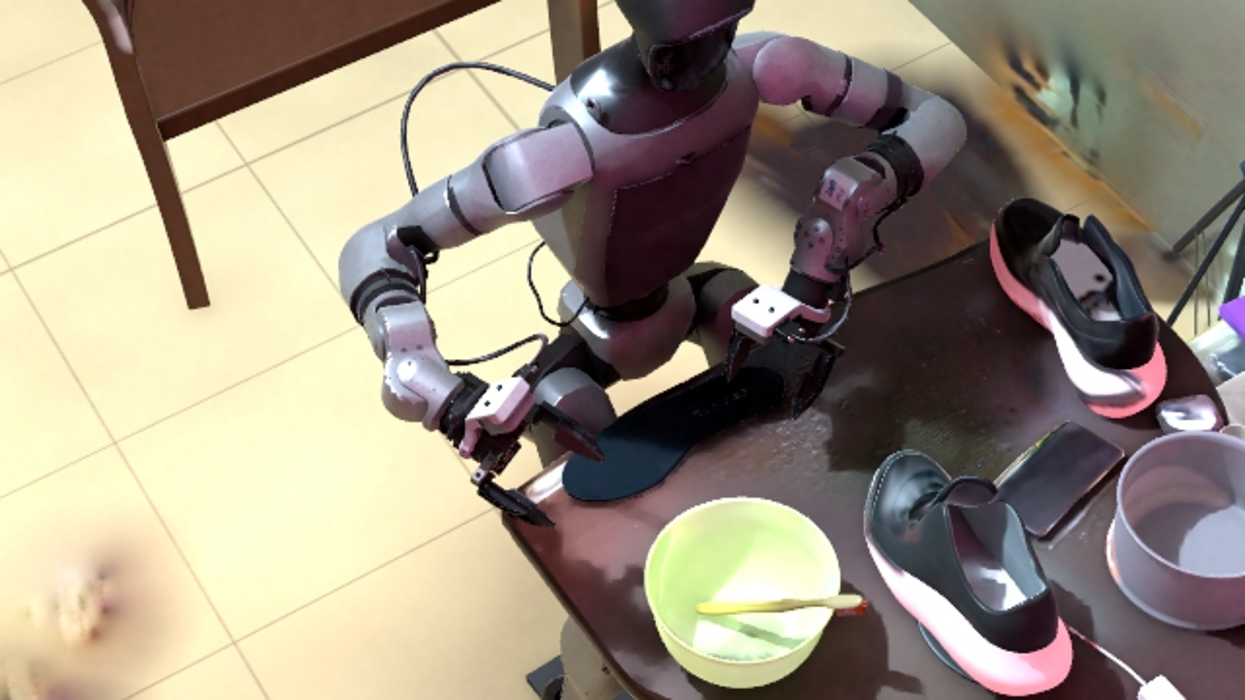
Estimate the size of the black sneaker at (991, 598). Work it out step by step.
True span ≈ 28.2 cm
Edges: (883, 464), (1060, 682)
Span in pixels = √((1060 − 883)² + (682 − 464)²) = 281 px
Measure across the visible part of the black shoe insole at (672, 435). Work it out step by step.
True span ≈ 26.6 cm
Edges: (564, 489), (783, 380)
Span in pixels = √((783 − 564)² + (489 − 380)²) = 245 px
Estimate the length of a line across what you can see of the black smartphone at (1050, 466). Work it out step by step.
True span ≈ 7.6 cm
Edges: (1031, 447), (1081, 497)
Span in pixels = √((1081 − 1031)² + (497 − 447)²) = 71 px
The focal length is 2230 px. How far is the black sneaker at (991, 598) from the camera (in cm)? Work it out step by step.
Depth = focal length × true span ÷ span in pixels = 2230 × 28.2 ÷ 281 = 223.8 cm
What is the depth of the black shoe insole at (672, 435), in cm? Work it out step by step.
Depth = focal length × true span ÷ span in pixels = 2230 × 26.6 ÷ 245 = 242.1 cm
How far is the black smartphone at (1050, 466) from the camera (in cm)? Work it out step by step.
Depth = focal length × true span ÷ span in pixels = 2230 × 7.6 ÷ 71 = 238.7 cm
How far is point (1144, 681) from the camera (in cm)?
212.5
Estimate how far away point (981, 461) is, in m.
2.295
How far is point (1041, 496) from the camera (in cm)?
225.2
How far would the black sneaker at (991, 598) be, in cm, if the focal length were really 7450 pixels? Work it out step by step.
Depth = focal length × true span ÷ span in pixels = 7450 × 28.2 ÷ 281 = 747.7 cm
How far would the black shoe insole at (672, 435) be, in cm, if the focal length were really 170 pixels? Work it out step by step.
Depth = focal length × true span ÷ span in pixels = 170 × 26.6 ÷ 245 = 18.5 cm
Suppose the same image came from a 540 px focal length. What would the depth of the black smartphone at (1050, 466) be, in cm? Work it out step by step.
Depth = focal length × true span ÷ span in pixels = 540 × 7.6 ÷ 71 = 57.8 cm
